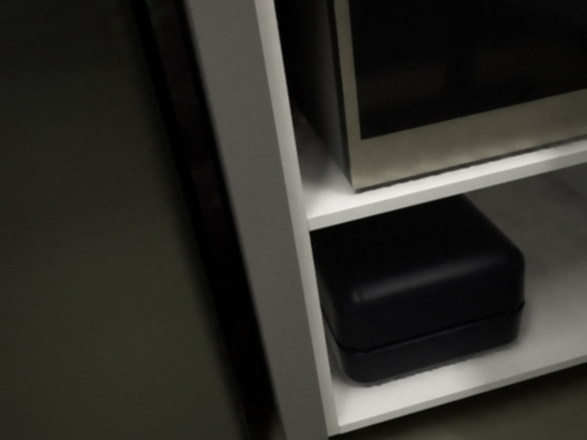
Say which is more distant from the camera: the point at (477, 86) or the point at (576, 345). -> the point at (576, 345)
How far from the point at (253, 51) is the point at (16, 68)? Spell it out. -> two hundred thirty-three millimetres
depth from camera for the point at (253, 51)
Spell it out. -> five hundred ninety millimetres
